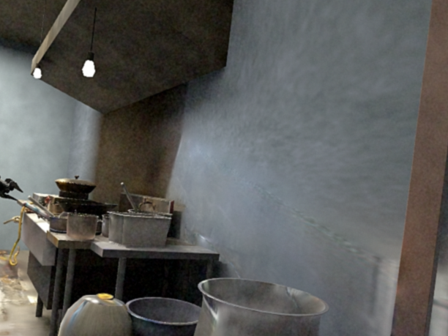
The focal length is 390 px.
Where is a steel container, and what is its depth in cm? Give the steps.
Position in the image: (83, 228)
Opposite edges: (66, 225), (96, 227)
Span in the image = sqrt((96 - 66)^2 + (227 - 225)^2) = 30 px
True span ≈ 14.9 cm
Depth = focal length * true span / span in the image = 390 * 14.9 / 30 = 193.7 cm
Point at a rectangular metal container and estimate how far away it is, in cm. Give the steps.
Position in the image: (129, 227)
Opposite edges: (109, 227), (167, 231)
Span in the image = sqrt((167 - 109)^2 + (231 - 227)^2) = 58 px
True span ≈ 31.0 cm
Depth = focal length * true span / span in the image = 390 * 31.0 / 58 = 208.4 cm
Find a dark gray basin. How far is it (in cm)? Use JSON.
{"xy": [161, 334], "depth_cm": 140.6}
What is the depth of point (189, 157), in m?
2.529
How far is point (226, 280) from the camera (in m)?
1.489
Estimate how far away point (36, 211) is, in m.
2.186
